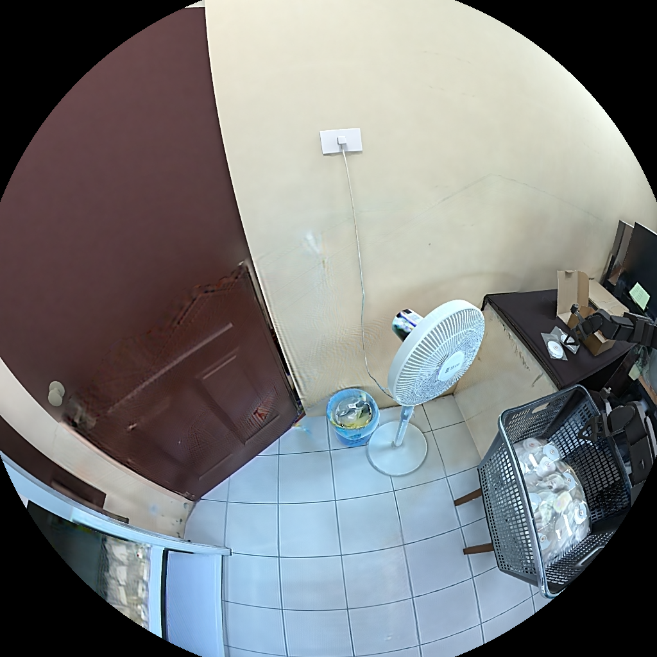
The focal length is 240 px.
- What's the distance to the point at (373, 422) from the camera position? [metres]
- About 1.103 meters
- Tell which is farther away: the blue bucket near (355, 436) or the dark plastic basket near (559, 421).
- The blue bucket
- how far the dark plastic basket near (559, 421) from the blue bucket near (355, 436)
[metres]
- About 0.928 meters
- Report the point-to-point distance between the point at (396, 376) and the point at (339, 439). [metres]
- About 0.869 meters
